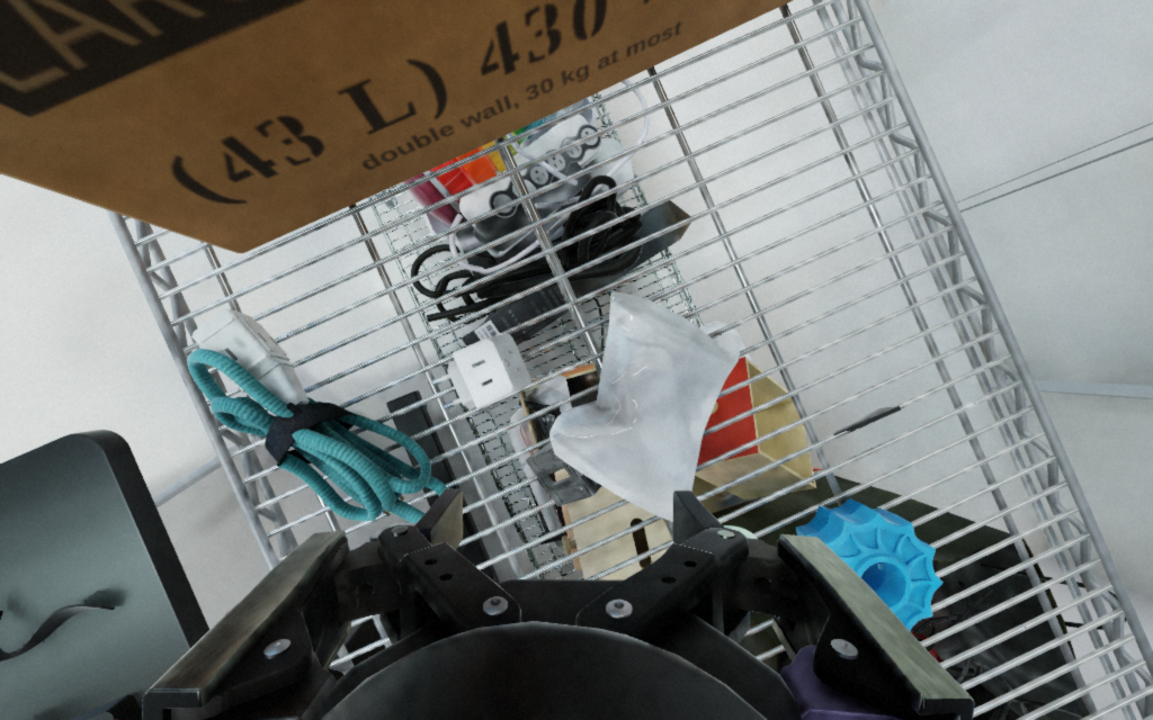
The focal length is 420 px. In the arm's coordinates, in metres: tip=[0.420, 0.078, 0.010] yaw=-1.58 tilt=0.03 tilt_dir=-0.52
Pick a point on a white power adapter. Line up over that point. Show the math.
White power adapter: at (500, 358)
Going straight down, the gripper lands at: (569, 465)
Gap right in the picture ≈ -0.042 m
Gap up in the picture ≈ 0.066 m
Picture right, in the arm's axes = (cos(yaw), sin(yaw)) = (cos(-1.58), sin(-1.58)) = (-0.009, -1.000)
Picture up, in the arm's axes = (-sin(yaw), cos(yaw)) = (1.000, -0.009)
Move = gap right * picture right + gap up * picture up = -0.042 * (-0.009, -1.000) + 0.066 * (1.000, -0.009) = (0.066, 0.041) m
Goal = tip + move = (0.420, 0.078) + (0.066, 0.041) = (0.486, 0.119) m
Distance to move = sqrt(0.066^2 + 0.041^2) = 0.078 m
Lined up before moving (within 0.02 m)? 0.078 >= 0.02, so no
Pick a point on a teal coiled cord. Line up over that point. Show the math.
Teal coiled cord: at (275, 378)
Going straight down, the gripper lands at: (569, 465)
Gap right in the picture ≈ -0.173 m
Gap up in the picture ≈ 0.054 m
Picture right, in the arm's axes = (cos(yaw), sin(yaw)) = (cos(-1.58), sin(-1.58)) = (-0.009, -1.000)
Picture up, in the arm's axes = (-sin(yaw), cos(yaw)) = (1.000, -0.009)
Move = gap right * picture right + gap up * picture up = -0.173 * (-0.009, -1.000) + 0.054 * (1.000, -0.009) = (0.056, 0.173) m
Goal = tip + move = (0.420, 0.078) + (0.056, 0.173) = (0.476, 0.251) m
Distance to move = sqrt(0.056^2 + 0.173^2) = 0.182 m
Lined up before moving (within 0.02 m)? 0.182 >= 0.02, so no
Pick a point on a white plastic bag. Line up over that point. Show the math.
White plastic bag: at (640, 441)
Going straight down, the gripper lands at: (569, 465)
Gap right in the picture ≈ 0.041 m
Gap up in the picture ≈ 0.016 m
Picture right, in the arm's axes = (cos(yaw), sin(yaw)) = (cos(-1.58), sin(-1.58)) = (-0.009, -1.000)
Picture up, in the arm's axes = (-sin(yaw), cos(yaw)) = (1.000, -0.009)
Move = gap right * picture right + gap up * picture up = 0.041 * (-0.009, -1.000) + 0.016 * (1.000, -0.009) = (0.016, -0.041) m
Goal = tip + move = (0.420, 0.078) + (0.016, -0.041) = (0.436, 0.037) m
Distance to move = sqrt(0.016^2 + (-0.041)^2) = 0.044 m
Lined up before moving (within 0.02 m)? 0.044 >= 0.02, so no
